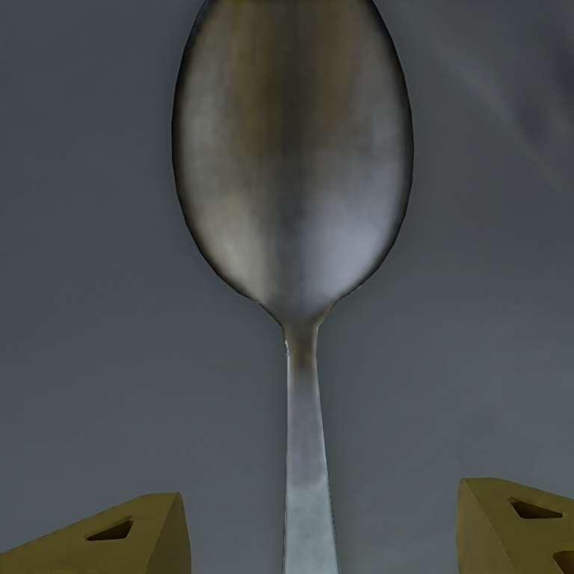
1. Kindly provide the distance between the surface at (345,175) and the surface at (90,378). Tell me briefly.
Around 0.066m.
2. Looking at this photo, what's the depth of the surface at (353,33)? Tell me briefly.
I'd estimate 0.111m.
3. From where this photo was taken, how far away is the surface at (203,185)? Tell me briefly.
It's 0.121m away.
4. From where the camera is, is the surface at (231,570) the more distant one compared to the surface at (345,175)? Reply YES or NO.
YES
5. Report the depth value at the surface at (90,378). Tell me briefly.
Close to 0.140m.
6. Checking: how far is the surface at (188,530) from my camera right now? Tell me briefly.
About 0.154m.
7. How long would a straight line from the surface at (255,148) to the surface at (353,33) be? Tell me briefly.
It comes to 0.025m.
8. Estimate how far from the lens the surface at (255,148) is. Tell me briefly.
0.122m.
